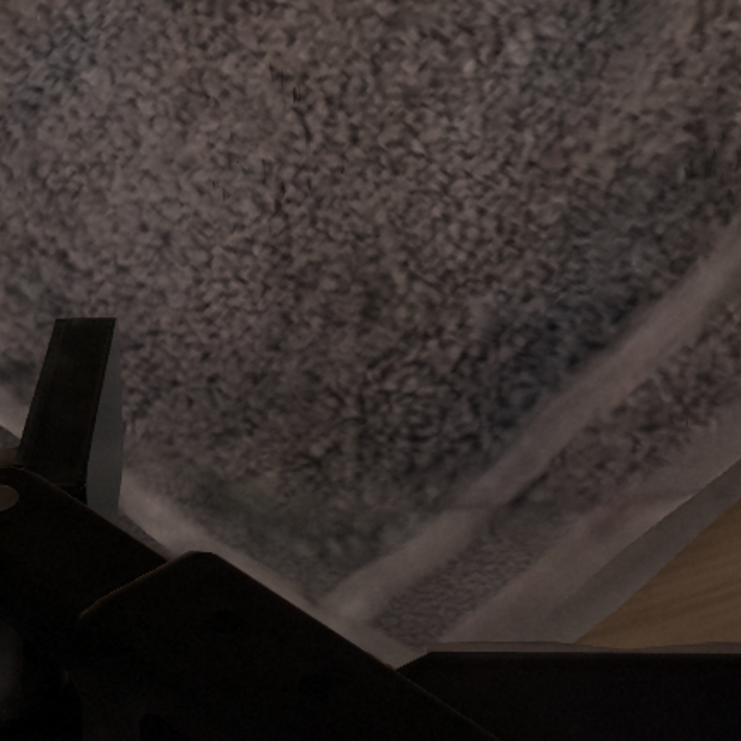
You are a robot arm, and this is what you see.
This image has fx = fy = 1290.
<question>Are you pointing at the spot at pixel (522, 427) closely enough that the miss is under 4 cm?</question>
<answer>no</answer>
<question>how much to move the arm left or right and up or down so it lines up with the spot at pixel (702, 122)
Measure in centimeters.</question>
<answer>5.2 cm right / 0.9 cm up</answer>
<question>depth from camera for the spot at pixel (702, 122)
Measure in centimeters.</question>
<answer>22.1 cm</answer>
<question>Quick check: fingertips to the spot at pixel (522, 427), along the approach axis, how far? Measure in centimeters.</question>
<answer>6.4 cm</answer>
